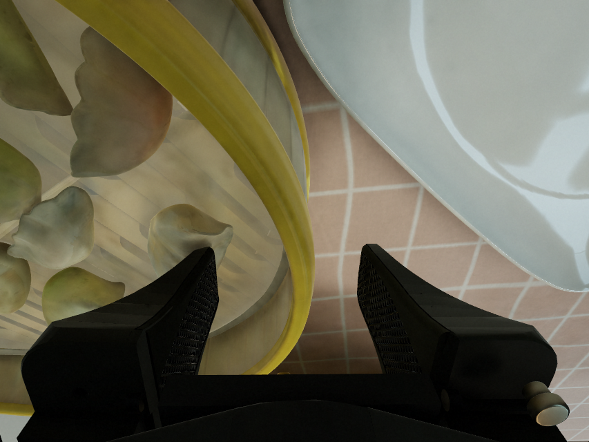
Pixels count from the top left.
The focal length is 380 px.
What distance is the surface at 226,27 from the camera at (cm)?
10 cm
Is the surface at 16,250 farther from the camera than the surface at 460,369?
yes
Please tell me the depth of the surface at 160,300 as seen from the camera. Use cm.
10 cm
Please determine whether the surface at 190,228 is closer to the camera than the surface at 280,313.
yes
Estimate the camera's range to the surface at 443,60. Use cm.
14 cm
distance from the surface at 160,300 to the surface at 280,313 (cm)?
8 cm
